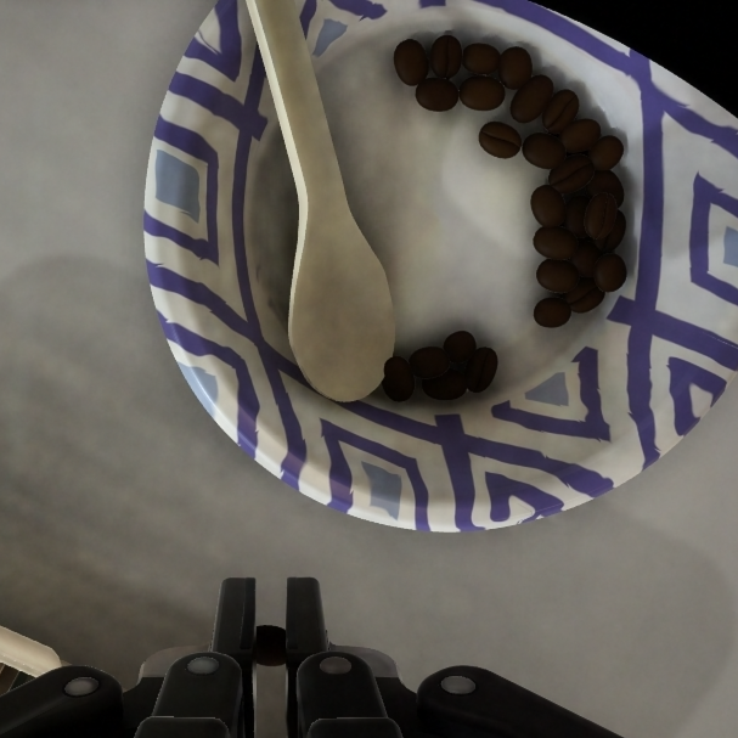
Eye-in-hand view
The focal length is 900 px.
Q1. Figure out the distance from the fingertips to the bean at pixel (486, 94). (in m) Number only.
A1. 0.142

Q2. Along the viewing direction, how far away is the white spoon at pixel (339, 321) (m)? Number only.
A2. 0.241

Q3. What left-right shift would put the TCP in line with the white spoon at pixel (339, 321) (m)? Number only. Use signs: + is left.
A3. -0.019

